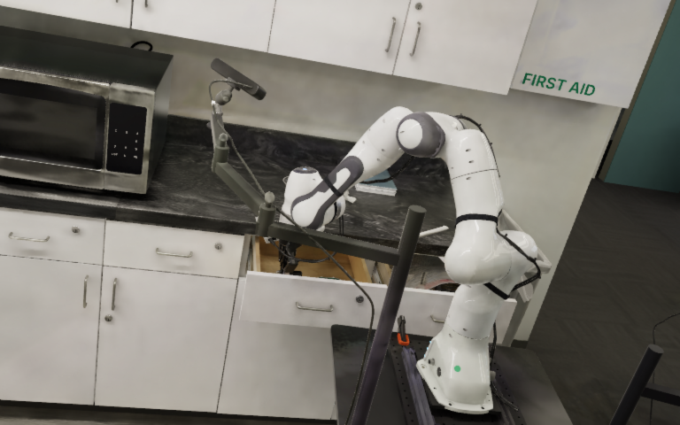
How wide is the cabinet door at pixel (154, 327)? about 1.3 feet
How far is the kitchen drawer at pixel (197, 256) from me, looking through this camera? about 6.7 feet
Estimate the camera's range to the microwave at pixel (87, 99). about 6.0 feet
